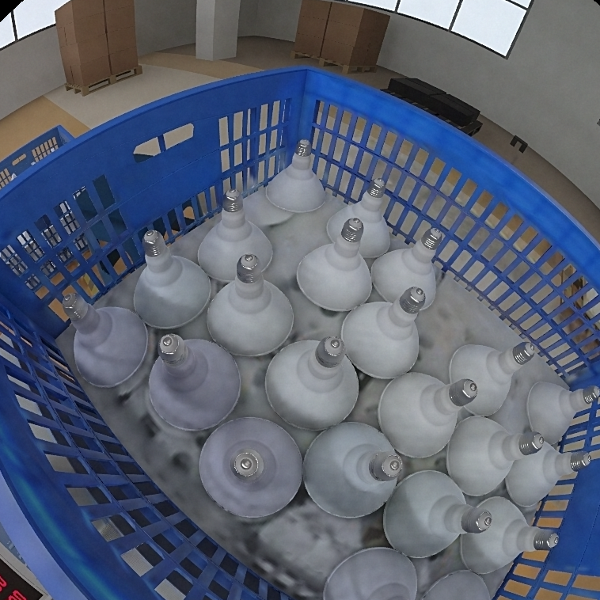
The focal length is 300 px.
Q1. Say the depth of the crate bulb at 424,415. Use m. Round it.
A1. about 0.30 m

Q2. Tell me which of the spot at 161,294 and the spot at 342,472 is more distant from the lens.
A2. the spot at 161,294

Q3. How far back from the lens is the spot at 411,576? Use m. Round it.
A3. about 0.21 m

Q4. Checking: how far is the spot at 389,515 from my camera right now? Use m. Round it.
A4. about 0.27 m

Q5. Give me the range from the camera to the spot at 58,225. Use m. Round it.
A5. about 0.27 m

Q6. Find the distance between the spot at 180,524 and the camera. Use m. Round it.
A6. about 0.31 m

